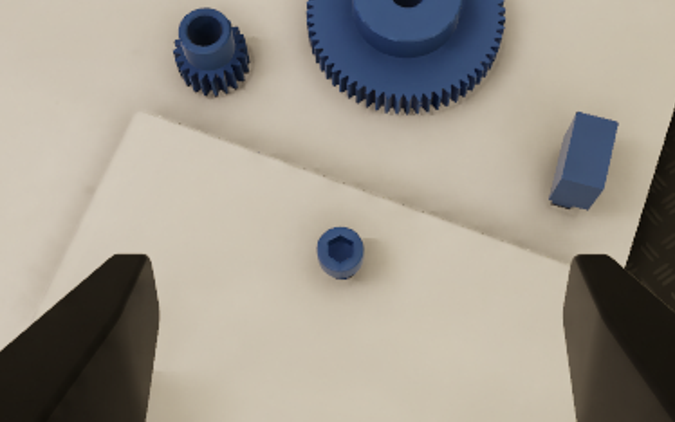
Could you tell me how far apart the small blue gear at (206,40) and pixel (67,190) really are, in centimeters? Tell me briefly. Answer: Around 6.3 cm.
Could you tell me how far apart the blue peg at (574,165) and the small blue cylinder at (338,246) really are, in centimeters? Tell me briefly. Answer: Around 6.9 cm.
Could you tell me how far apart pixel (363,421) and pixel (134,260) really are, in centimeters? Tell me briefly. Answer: Around 15.1 cm.
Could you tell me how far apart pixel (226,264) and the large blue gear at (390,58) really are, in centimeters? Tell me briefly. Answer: Around 8.1 cm.
